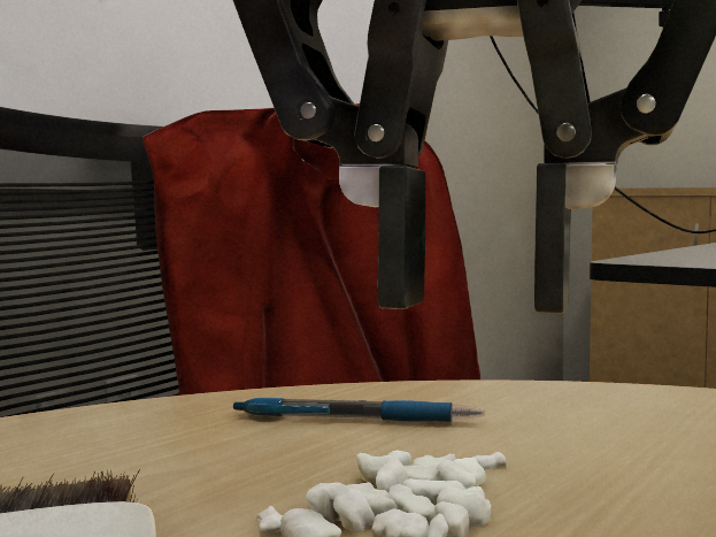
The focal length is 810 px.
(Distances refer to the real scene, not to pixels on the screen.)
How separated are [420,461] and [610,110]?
21.6 centimetres

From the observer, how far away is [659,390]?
1.685 ft

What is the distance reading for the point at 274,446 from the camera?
0.42 meters

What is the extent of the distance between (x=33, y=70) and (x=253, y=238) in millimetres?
886

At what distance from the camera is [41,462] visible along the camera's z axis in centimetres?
40.2

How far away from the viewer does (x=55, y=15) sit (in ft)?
4.77

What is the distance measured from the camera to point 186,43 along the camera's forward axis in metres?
1.68

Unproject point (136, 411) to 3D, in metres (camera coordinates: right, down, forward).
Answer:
(-0.129, 0.084, 0.495)

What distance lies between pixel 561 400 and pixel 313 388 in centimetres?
16.3

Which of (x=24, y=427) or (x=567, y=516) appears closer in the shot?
(x=567, y=516)

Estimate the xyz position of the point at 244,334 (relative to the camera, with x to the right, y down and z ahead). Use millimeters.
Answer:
(-91, 54, 682)

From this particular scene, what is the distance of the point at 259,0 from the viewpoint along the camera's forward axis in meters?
0.21

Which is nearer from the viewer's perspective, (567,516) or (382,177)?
(382,177)

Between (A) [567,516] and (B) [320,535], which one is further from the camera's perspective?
(A) [567,516]

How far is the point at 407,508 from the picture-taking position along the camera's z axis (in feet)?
1.02

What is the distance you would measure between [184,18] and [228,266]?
110.8 cm

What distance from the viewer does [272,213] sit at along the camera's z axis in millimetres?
744
